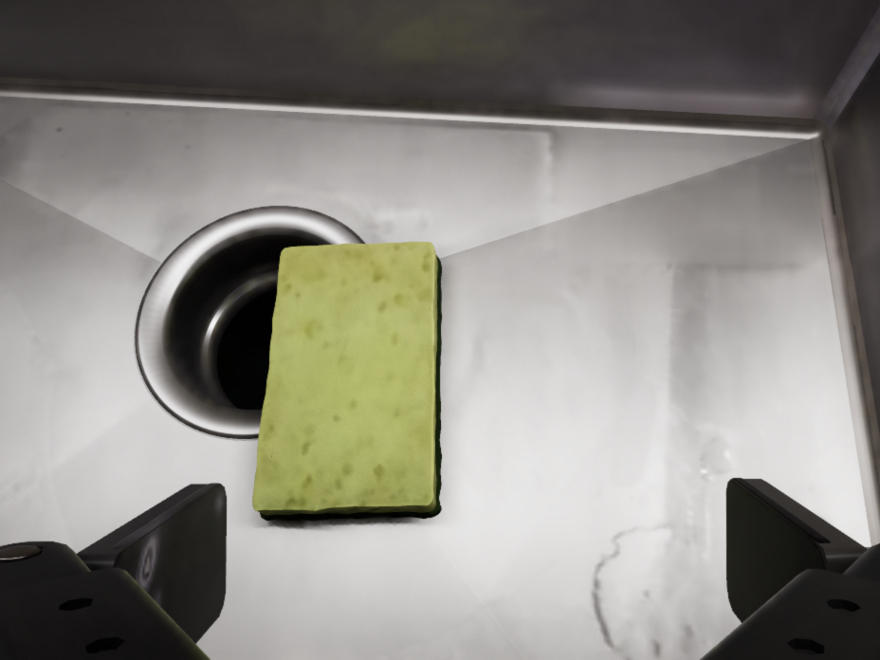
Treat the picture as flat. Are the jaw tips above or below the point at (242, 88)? below
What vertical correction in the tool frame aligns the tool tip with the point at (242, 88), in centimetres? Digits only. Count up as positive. 15
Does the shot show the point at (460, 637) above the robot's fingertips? no
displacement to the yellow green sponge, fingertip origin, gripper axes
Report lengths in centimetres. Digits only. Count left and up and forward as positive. [4, 1, 16]
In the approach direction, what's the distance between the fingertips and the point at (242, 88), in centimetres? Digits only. 23
